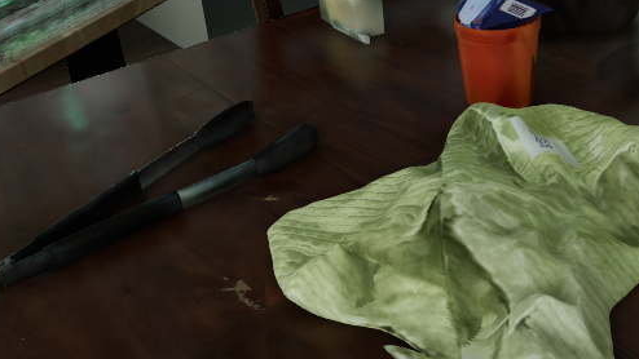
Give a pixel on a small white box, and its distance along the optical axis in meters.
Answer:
[361, 3], 0.967 meters

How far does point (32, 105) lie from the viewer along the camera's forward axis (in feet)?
3.047

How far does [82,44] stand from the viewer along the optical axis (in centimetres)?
110.6

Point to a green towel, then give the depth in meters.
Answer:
[534,186], 0.595 meters

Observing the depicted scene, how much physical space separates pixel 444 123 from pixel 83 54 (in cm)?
62.3

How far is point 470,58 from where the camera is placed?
765 mm

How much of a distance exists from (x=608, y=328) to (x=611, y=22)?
1.629 ft

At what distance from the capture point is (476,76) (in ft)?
2.527

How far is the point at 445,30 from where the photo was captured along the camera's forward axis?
38.77 inches

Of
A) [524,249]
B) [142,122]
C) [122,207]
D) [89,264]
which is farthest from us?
[142,122]

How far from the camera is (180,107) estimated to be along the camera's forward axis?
878mm

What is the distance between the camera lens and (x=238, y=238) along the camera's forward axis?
2.131ft

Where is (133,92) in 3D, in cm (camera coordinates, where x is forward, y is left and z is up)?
(92.8, 20.3, 9.5)

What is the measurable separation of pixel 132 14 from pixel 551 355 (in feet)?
2.924

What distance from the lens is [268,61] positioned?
3.159 feet

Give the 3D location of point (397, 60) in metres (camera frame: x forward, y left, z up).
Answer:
(0.923, -0.085, 0.129)

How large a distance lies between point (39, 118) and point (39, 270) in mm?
305

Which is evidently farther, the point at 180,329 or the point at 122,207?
the point at 122,207

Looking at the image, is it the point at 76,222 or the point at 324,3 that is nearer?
the point at 76,222
